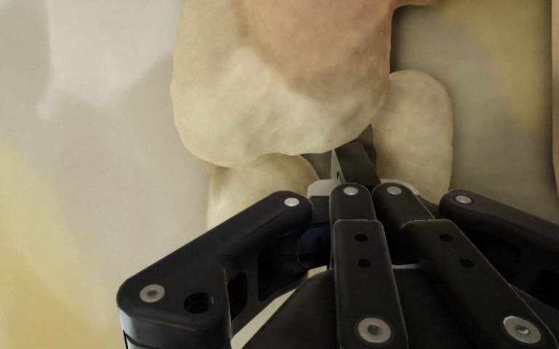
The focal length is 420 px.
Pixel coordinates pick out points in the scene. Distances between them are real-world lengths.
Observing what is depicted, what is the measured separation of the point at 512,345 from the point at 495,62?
108 millimetres

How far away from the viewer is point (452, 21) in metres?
0.150

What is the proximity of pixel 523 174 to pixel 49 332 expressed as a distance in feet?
0.895

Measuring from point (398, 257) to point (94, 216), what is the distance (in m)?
0.182

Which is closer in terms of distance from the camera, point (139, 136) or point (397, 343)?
point (397, 343)

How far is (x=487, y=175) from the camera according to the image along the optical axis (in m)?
0.153

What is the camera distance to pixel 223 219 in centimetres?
17.0

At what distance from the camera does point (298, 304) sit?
8.7cm

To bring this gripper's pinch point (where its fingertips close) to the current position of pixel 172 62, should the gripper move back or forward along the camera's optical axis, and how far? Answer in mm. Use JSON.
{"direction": "forward", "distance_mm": 25}

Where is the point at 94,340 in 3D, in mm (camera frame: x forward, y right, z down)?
(248, -108, 98)

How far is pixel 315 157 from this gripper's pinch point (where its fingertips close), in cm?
1.4

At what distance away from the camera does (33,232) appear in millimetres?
254

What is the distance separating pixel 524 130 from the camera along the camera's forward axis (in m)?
0.146

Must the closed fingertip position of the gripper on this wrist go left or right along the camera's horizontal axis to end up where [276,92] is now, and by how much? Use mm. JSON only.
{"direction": "left", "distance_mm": 27}

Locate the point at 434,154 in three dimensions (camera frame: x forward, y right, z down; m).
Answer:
(0.153, 0.056, -0.007)

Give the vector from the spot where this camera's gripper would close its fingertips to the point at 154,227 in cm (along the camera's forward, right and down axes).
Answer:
(4.8, -9.1, 3.1)

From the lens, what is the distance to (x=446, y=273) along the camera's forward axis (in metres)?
0.087

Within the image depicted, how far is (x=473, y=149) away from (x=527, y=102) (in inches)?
0.91

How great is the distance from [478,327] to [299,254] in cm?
5.3

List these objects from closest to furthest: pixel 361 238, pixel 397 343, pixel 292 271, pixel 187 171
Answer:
pixel 397 343, pixel 361 238, pixel 292 271, pixel 187 171

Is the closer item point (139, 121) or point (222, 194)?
point (222, 194)

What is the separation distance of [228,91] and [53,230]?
0.177m

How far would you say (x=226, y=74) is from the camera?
0.130 metres

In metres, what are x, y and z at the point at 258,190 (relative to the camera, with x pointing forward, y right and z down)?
(0.163, -0.008, 0.006)

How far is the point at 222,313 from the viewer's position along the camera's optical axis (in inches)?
3.24

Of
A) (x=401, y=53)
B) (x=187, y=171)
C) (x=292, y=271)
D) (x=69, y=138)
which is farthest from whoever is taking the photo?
(x=69, y=138)

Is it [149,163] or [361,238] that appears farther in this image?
[149,163]
